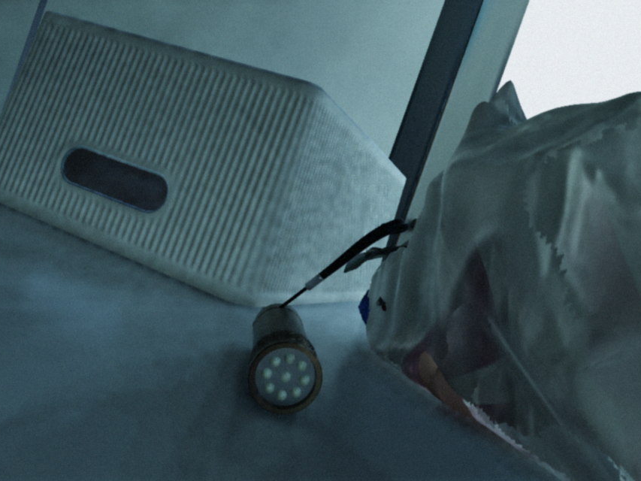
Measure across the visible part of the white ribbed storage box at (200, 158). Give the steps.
Physical size ≈ 16.3 cm
Edges: (153, 269), (242, 63)
Apparent size = sqrt((242 - 153)^2 + (269 - 63)^2) = 224 px
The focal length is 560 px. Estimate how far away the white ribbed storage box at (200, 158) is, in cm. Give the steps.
Distance = focal length * physical size / apparent size = 560 * 16.3 / 224 = 40.8 cm
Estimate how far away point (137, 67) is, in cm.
43.2
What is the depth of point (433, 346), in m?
0.285
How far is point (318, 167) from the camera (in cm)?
43.1
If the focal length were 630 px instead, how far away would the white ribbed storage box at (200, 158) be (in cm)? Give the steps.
Distance = focal length * physical size / apparent size = 630 * 16.3 / 224 = 45.8 cm
